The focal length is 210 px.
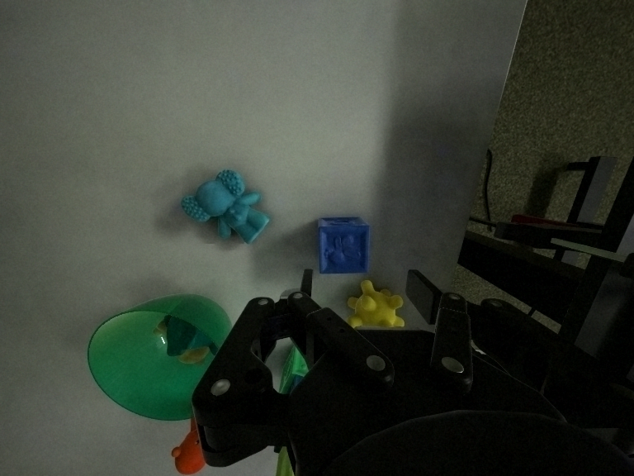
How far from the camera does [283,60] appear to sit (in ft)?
0.741

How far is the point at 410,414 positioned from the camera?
61mm

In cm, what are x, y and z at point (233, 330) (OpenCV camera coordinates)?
(-3.6, 4.0, 9.0)

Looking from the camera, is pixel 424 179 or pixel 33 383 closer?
pixel 424 179

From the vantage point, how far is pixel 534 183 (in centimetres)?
87.2

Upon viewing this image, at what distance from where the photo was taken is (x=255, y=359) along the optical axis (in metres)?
0.077

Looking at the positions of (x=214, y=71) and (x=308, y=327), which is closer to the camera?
(x=308, y=327)

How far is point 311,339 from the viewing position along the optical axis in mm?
96

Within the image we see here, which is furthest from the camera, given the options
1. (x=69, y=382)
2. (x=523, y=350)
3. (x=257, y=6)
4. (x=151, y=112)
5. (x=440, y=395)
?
(x=69, y=382)

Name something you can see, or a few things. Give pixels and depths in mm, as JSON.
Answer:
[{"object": "blue cube", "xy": [351, 232], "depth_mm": 222}, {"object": "light blue toy", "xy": [229, 190], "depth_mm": 233}]

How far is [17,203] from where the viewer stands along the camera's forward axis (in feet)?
0.874

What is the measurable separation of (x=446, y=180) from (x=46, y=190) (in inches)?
19.39

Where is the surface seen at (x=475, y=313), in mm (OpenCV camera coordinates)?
(83, 40, 111)

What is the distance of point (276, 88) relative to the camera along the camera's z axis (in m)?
0.232

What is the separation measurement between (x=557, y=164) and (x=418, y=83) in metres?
1.067

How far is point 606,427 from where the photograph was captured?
0.207 feet

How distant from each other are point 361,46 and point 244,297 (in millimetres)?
331

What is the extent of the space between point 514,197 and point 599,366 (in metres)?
1.115
